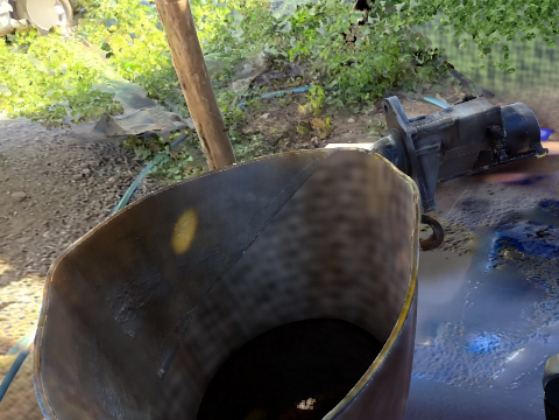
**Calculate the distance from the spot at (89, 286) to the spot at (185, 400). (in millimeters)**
176 millimeters

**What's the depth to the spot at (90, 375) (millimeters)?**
494 millimeters

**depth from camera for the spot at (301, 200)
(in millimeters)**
713 millimeters

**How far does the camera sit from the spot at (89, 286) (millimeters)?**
568 millimeters

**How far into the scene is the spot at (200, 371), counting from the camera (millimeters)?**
677 millimeters

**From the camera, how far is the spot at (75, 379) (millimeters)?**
465 millimeters

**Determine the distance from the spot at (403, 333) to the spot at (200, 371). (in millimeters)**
354 millimeters

